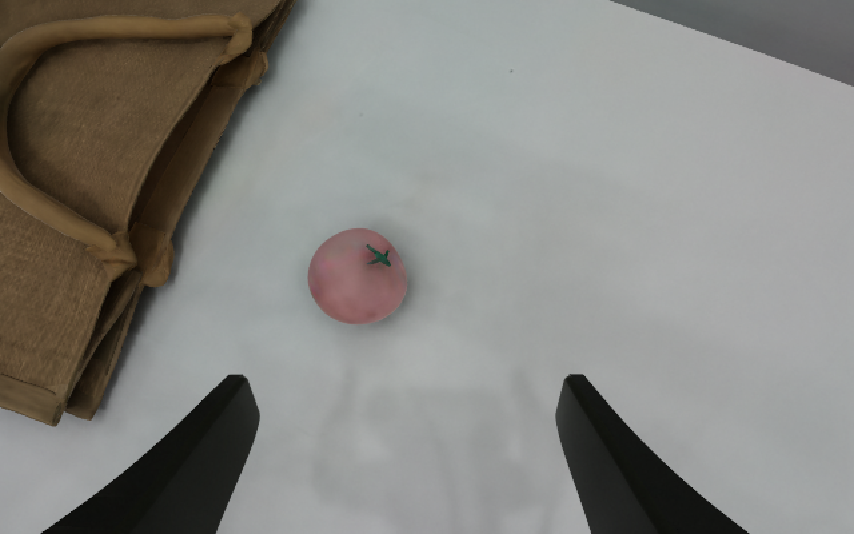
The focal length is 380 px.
- teleop check: sideways distance from claw to the round pinkish-red toy? (in m) Answer in JSON. Count right as positive.
- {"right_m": -0.034}
- sideways offset point column 835, row 507 vs gripper
(in m) Answer in JSON. Count right as positive.
- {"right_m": 0.258}
- The gripper needs to line up with point column 453, row 63; what side-to-side move does that take? (in m) Answer in JSON. Positive means right.
- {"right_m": 0.029}
- Move the end effector until it points at point column 142, row 60 — how far in each direction, sideways and vertical? (in m) Answer in JSON. Use signs: + is right and down.
- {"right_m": -0.204, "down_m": -0.087}
- In gripper-forward terms, how far away is the round pinkish-red toy from the tips? (in m) Answer in JSON.
- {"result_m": 0.103}
- How much farther forward along the approach axis is point column 835, row 507 than the fingertips? (in m) Answer in JSON.
- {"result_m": 0.039}
- How far does the hand need to go straight ahead to be even with point column 453, row 63? (in m) Answer in JSON.
- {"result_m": 0.283}
